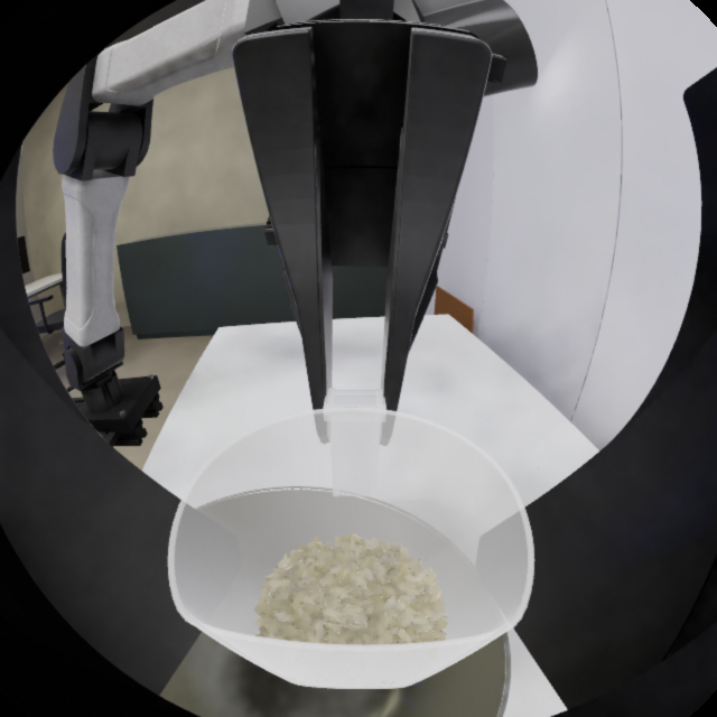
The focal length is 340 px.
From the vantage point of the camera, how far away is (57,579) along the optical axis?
0.024 m

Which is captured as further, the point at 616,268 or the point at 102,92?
the point at 616,268

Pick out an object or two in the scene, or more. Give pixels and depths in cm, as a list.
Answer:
- translucent container (313,556): 9.8 cm

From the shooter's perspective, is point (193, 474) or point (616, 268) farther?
point (616, 268)

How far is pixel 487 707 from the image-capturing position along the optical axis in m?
0.087

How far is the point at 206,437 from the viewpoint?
1.297ft

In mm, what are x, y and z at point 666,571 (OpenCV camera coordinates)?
(39, 27, 24)

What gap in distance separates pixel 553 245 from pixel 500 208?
21.6 centimetres

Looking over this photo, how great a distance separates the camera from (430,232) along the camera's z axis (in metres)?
0.084

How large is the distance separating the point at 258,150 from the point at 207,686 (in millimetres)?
288

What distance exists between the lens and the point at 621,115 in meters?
0.279

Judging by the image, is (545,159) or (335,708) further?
(545,159)

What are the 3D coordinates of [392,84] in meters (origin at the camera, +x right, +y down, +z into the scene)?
(0.010, -0.080, 0.075)

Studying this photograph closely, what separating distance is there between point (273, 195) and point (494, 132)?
80.2cm

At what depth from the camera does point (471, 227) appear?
83.1 centimetres

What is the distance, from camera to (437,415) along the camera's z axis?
0.447 metres

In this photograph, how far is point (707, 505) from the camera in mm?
21

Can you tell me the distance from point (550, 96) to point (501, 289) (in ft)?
1.444
